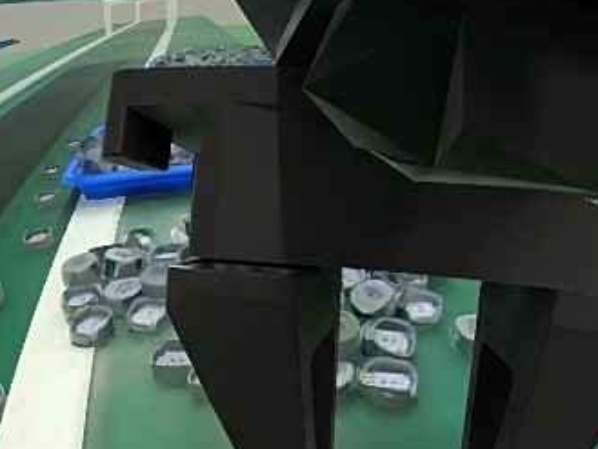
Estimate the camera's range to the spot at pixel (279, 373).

approx. 3 in

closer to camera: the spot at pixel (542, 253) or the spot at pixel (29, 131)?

the spot at pixel (542, 253)

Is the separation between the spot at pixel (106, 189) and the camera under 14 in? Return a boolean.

false

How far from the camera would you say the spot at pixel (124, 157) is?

approx. 3 in

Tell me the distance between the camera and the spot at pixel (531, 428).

approx. 3 in

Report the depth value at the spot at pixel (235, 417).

approx. 3 in

